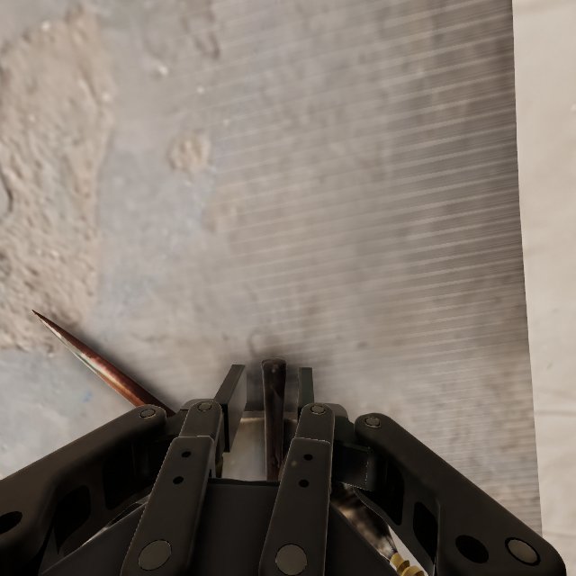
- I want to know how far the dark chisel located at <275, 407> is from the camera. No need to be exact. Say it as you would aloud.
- Sixteen centimetres
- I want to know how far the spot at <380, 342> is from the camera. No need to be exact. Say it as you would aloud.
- Sixteen centimetres
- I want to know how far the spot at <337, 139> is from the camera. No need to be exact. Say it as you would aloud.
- Thirteen centimetres
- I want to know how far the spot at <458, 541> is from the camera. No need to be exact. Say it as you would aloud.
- Seven centimetres
